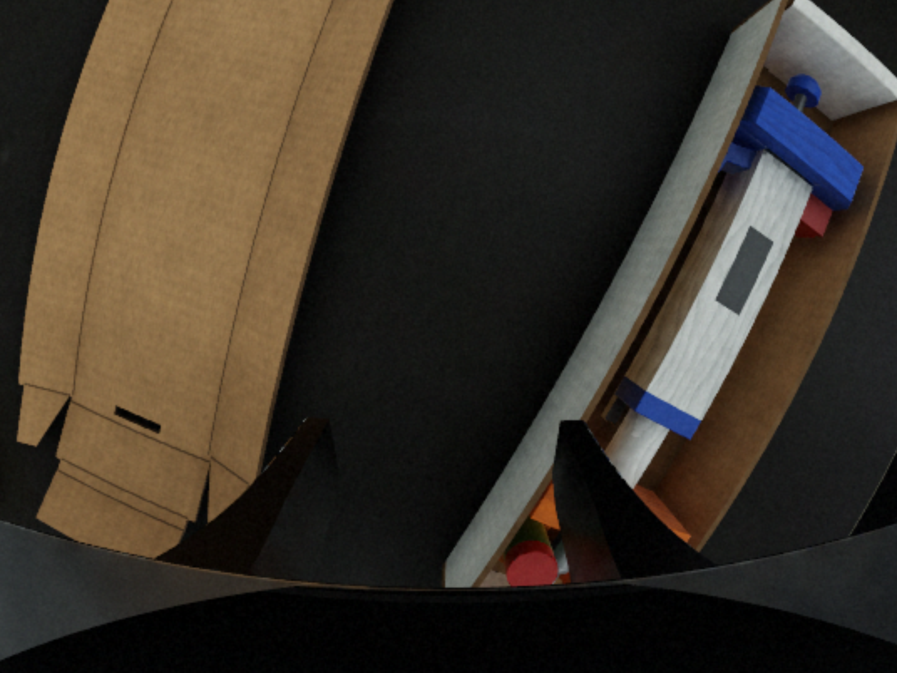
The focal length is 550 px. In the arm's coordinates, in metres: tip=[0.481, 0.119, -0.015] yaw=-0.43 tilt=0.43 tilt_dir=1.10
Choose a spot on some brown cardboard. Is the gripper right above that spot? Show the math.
Brown cardboard: at (181, 287)
Spot straight below the gripper: (445, 382)
Error right in the image ≈ -0.108 m
Error up in the image ≈ 0.037 m
Image right, in the arm's axes = (cos(yaw), sin(yaw)) = (cos(-0.43), sin(-0.43)) = (0.909, -0.417)
Image up, in the arm's axes = (-sin(yaw), cos(yaw)) = (0.417, 0.909)
Move = error right × image right + error up × image up = -0.108 × (0.909, -0.417) + 0.037 × (0.417, 0.909) = (-0.083, 0.079) m
Goal = tip + move = (0.481, 0.119) + (-0.083, 0.079) = (0.398, 0.198) m
Distance to move = √((-0.083)² + 0.079²) = 0.115 m
Lined up (within 0.02 m)? 0.115 ≥ 0.02, so no
